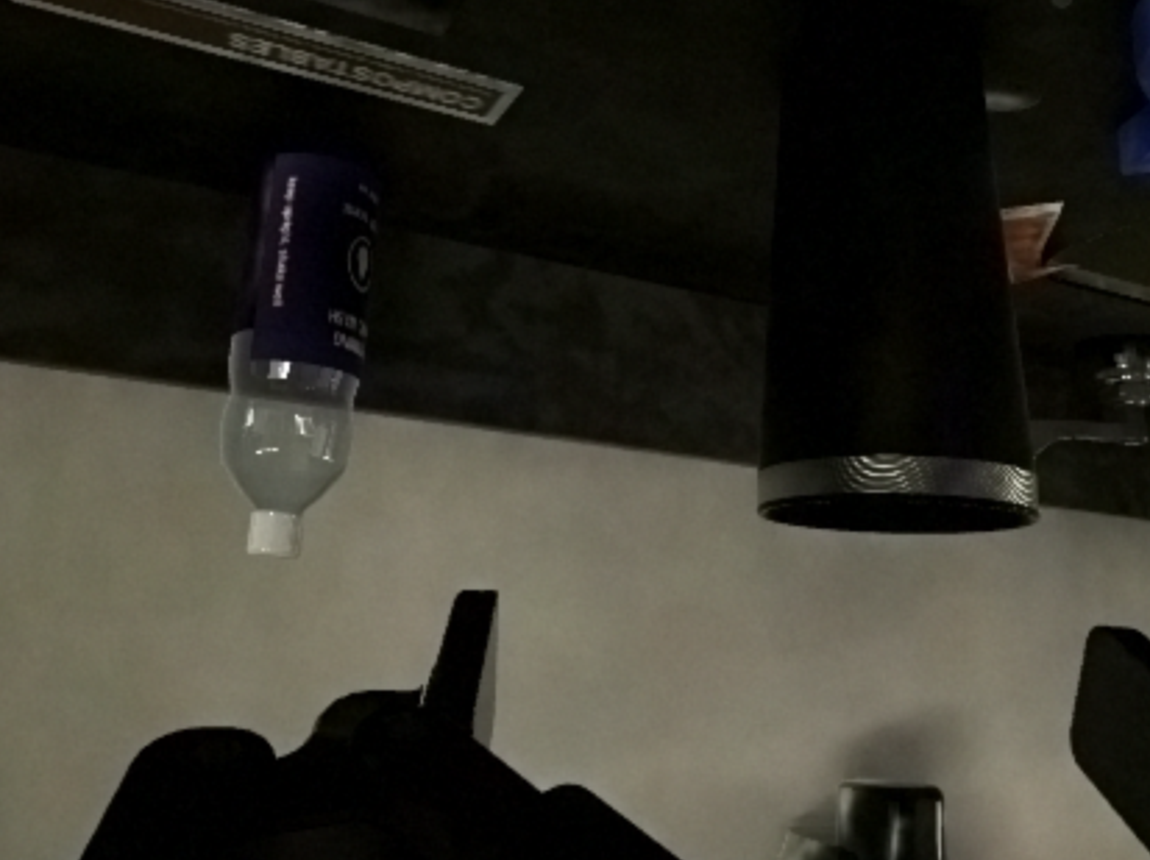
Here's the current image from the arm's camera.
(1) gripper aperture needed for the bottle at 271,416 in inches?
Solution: I'd say 2 in.
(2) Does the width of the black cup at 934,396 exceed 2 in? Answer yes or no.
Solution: yes
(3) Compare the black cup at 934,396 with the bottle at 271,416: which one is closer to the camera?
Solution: The black cup, it seems.
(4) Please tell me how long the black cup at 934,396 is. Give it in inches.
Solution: Around 7 in, longest side.
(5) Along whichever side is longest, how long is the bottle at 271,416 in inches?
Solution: 6 in end to end.
